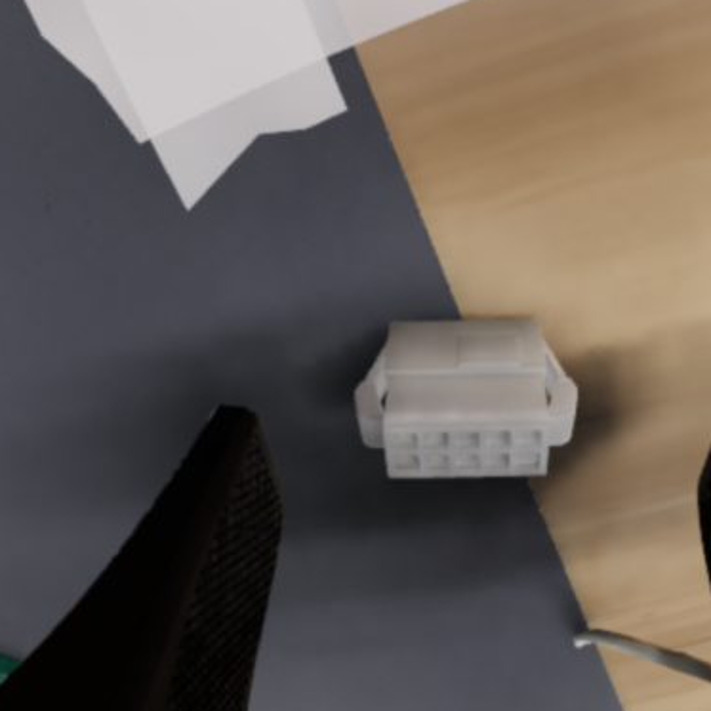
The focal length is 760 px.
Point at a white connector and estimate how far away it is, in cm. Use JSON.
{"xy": [498, 427], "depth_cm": 9.9}
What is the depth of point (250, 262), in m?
0.115
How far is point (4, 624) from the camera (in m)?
0.178
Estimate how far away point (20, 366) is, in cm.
12.7
